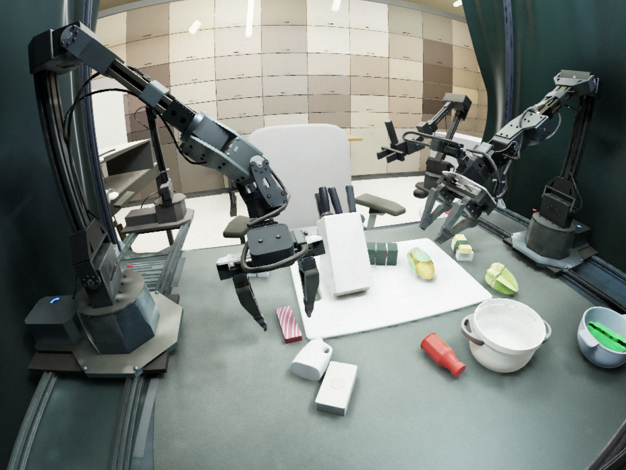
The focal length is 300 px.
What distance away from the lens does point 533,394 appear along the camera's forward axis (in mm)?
284

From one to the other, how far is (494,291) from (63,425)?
0.763 metres

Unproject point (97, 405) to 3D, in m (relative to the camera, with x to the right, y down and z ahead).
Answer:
(-0.303, 0.239, 0.292)

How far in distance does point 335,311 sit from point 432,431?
0.837 ft

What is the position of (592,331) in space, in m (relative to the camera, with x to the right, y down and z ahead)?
(0.465, 0.169, 0.322)

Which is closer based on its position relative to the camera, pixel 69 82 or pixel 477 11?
pixel 69 82

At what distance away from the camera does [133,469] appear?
0.222 metres

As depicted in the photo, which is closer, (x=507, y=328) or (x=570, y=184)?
(x=507, y=328)

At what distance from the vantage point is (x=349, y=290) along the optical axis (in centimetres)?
50.0

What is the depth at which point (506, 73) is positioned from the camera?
714 millimetres

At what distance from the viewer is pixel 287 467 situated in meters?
0.250

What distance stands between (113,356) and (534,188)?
43.82 inches

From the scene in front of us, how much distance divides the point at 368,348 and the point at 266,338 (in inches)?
6.17

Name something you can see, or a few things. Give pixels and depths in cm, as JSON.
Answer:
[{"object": "toy bowl", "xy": [612, 360], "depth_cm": 24.9}, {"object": "knife block", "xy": [343, 252], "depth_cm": 50.9}, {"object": "toy omelette sushi", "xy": [460, 241], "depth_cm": 63.0}, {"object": "white toy jug", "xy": [311, 365], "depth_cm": 35.3}, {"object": "white toy pot", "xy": [521, 328], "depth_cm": 37.8}]

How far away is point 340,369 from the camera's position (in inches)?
13.99

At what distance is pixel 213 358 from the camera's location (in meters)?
0.399

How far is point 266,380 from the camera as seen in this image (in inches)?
14.37

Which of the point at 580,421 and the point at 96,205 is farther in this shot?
the point at 96,205
